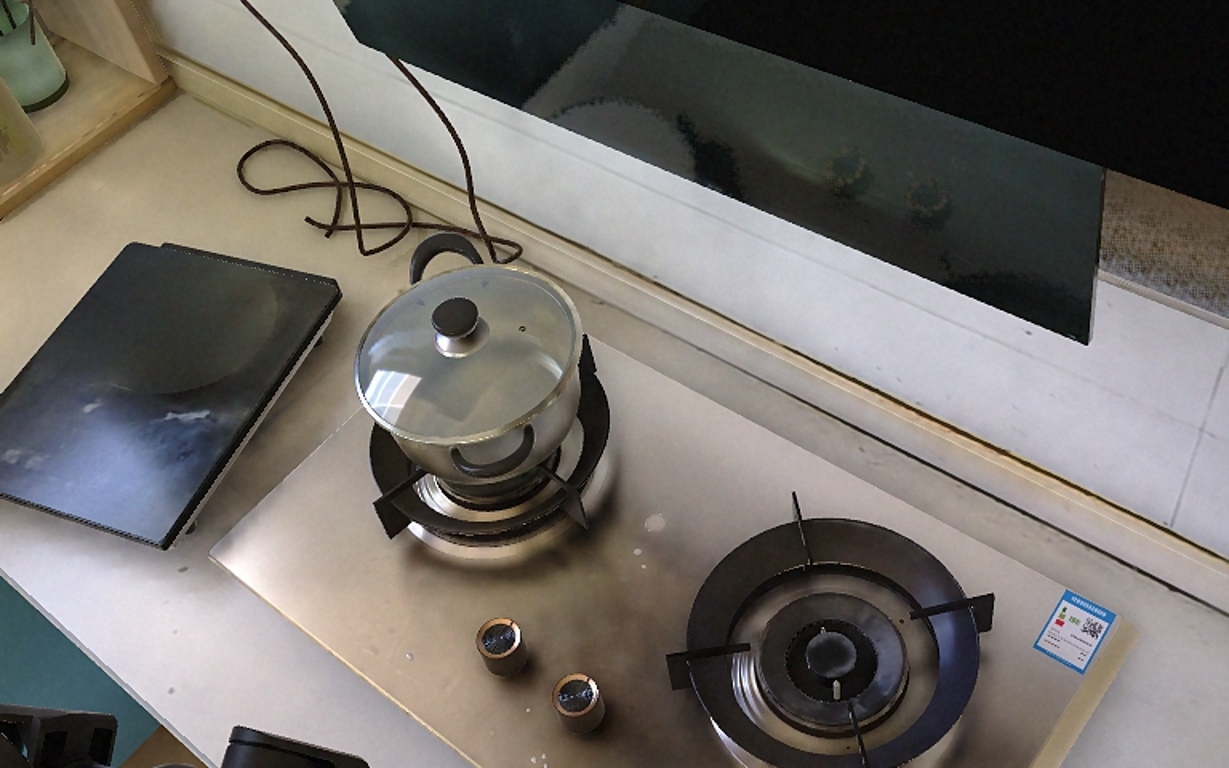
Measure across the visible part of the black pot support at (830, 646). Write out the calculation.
Real size ≈ 24.1 cm
Endpoints: (704, 582), (961, 714)
Size in the image = √((961 - 704)² + (714 - 582)²) = 289 px
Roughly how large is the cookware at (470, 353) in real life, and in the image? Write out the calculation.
Real size ≈ 21.4 cm
Endpoints: (363, 407), (572, 302)
Size in the image = √((572 - 363)² + (407 - 302)²) = 234 px
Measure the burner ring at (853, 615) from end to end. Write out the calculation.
Real size ≈ 12.3 cm
Endpoints: (758, 659), (905, 659)
Size in the image = 905 - 758 = 147 px
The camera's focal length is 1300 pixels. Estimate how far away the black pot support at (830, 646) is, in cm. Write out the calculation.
Distance = focal length · real size / size in the image = 1300 · 24.1 / 289 = 108.4 cm
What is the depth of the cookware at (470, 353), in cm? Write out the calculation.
Distance = focal length · real size / size in the image = 1300 · 21.4 / 234 = 118.9 cm
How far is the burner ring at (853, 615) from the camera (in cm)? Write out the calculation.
Distance = focal length · real size / size in the image = 1300 · 12.3 / 147 = 108.8 cm
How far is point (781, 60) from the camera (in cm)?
66.7
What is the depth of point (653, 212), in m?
1.305
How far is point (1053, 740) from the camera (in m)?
1.063
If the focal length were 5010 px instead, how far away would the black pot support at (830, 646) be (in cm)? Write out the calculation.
Distance = focal length · real size / size in the image = 5010 · 24.1 / 289 = 417.8 cm
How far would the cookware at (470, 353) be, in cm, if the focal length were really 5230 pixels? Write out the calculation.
Distance = focal length · real size / size in the image = 5230 · 21.4 / 234 = 478.3 cm
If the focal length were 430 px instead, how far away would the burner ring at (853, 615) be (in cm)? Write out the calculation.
Distance = focal length · real size / size in the image = 430 · 12.3 / 147 = 36.0 cm
